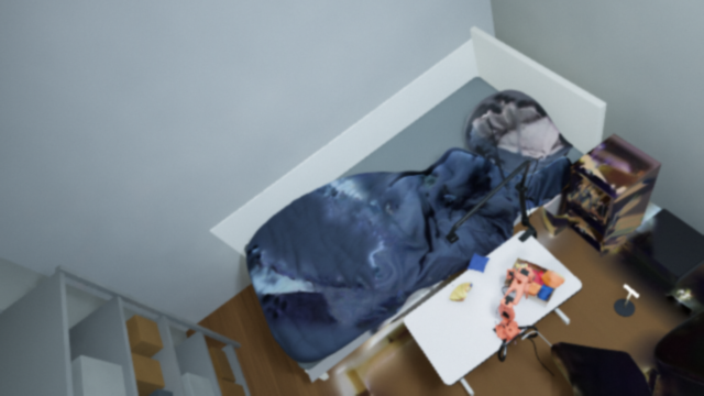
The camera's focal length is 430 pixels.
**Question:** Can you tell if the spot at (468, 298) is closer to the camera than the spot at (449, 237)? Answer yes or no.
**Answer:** no

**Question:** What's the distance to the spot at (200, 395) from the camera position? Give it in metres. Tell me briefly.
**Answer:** Maybe 2.4 m.

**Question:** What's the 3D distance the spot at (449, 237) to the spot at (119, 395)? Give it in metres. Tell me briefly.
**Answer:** About 1.6 m, straight-line.

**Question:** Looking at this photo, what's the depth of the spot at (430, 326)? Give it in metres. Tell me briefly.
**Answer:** Approximately 2.2 m.

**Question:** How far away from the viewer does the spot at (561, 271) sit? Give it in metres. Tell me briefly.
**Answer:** Estimated at 2.1 m.

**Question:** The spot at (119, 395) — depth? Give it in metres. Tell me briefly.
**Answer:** That's 1.9 m.

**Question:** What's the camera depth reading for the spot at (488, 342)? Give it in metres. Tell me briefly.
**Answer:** Roughly 2.0 m.

